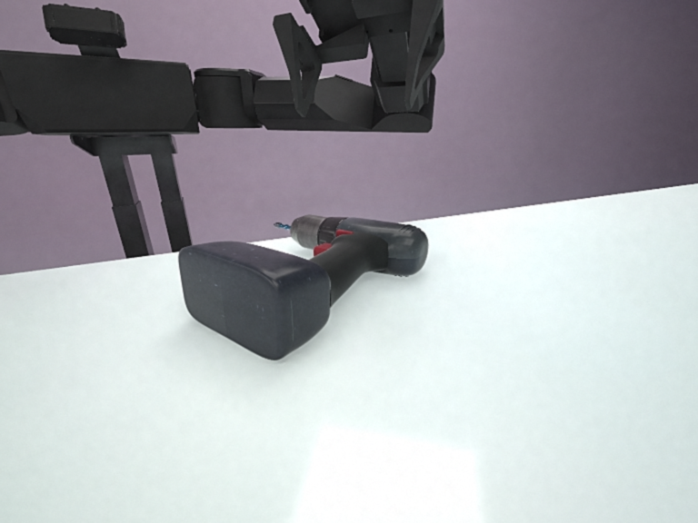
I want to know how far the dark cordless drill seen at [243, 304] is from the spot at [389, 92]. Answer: 0.434 meters
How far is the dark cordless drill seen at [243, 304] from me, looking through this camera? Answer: 0.195 meters
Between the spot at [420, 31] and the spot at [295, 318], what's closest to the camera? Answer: the spot at [295, 318]
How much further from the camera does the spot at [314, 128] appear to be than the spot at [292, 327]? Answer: 0.453 meters
